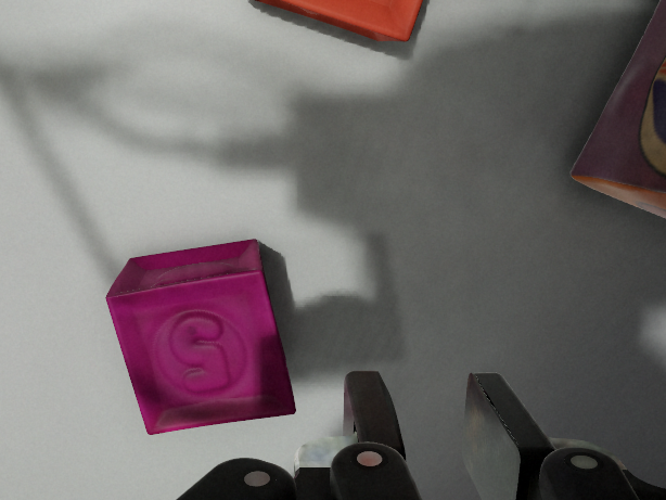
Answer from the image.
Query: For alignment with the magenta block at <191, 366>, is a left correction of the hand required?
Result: yes
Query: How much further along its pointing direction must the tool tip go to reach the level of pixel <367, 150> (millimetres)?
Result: 146mm
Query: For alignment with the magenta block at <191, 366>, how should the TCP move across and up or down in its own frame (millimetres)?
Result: left 61mm, then down 30mm
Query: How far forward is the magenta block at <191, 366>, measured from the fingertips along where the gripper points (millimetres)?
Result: 96mm
